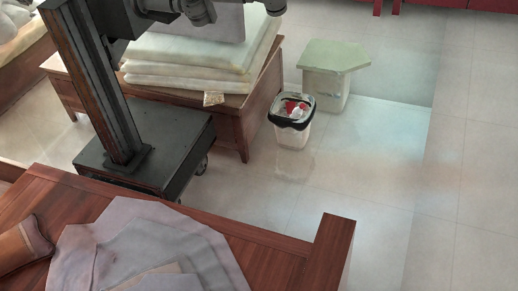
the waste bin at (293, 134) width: 0.27 m
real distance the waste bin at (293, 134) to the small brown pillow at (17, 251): 1.47 m
